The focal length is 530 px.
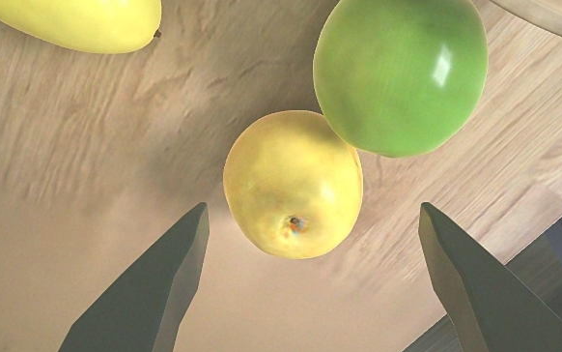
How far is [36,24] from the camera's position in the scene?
0.237m

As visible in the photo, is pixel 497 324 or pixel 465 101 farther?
pixel 465 101

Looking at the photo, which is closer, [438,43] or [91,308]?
[91,308]

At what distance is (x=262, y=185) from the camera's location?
0.824ft

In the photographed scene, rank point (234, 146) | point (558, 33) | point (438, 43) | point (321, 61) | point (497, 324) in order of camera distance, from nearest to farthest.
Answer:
point (497, 324) < point (558, 33) < point (438, 43) < point (321, 61) < point (234, 146)

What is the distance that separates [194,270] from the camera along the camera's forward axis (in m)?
0.183

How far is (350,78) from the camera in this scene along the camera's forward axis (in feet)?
0.714

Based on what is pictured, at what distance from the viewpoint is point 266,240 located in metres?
0.266

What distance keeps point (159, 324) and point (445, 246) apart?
9.3 cm

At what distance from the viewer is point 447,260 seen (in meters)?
0.169

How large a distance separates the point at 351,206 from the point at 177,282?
0.117 meters

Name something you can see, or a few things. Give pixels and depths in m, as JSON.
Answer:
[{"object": "yellow round fruit", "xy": [308, 190], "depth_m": 0.248}, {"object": "green apple", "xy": [422, 64], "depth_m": 0.206}]

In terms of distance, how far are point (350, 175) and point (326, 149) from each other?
0.70 inches

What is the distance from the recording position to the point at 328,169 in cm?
25.2

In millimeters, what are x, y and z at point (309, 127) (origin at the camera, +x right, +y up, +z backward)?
(15, 25, -265)

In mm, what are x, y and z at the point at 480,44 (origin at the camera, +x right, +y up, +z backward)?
(84, 56, -216)

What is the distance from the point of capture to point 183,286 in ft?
0.567
